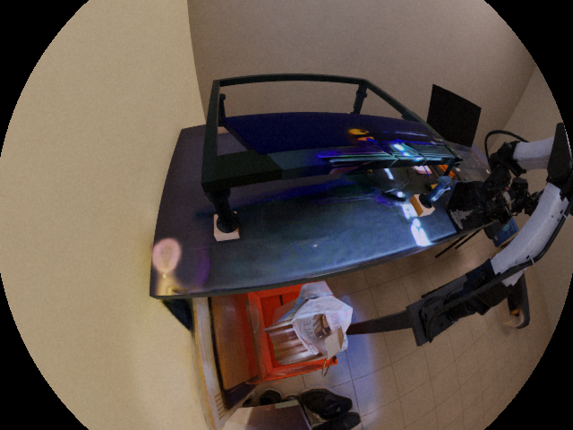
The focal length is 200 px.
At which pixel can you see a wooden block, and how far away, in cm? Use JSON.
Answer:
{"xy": [420, 208], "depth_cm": 45.6}

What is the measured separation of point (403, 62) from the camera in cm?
90.9

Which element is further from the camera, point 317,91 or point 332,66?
point 317,91

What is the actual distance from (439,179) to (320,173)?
0.33 metres

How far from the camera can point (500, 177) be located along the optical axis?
0.32 metres

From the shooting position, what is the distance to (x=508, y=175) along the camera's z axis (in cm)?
28.4

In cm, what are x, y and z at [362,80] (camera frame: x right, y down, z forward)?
(26.4, -47.0, 55.9)

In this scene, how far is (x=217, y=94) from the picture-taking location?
1.360ft

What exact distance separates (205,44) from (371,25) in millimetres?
919

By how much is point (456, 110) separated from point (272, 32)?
3.162 feet

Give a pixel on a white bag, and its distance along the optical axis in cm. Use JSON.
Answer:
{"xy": [295, 334], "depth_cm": 60.7}

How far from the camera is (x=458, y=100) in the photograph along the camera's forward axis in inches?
21.92

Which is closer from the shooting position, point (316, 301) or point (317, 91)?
point (316, 301)

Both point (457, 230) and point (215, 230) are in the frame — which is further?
point (457, 230)

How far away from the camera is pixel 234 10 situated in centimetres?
58.4

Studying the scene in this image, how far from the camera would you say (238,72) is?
0.89 metres

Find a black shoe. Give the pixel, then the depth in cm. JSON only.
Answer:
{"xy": [333, 408], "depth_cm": 66.2}

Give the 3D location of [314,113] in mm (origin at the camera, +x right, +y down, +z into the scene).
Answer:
(55, -199, 358)

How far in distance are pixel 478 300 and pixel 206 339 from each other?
705mm

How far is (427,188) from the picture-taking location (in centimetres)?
53.0
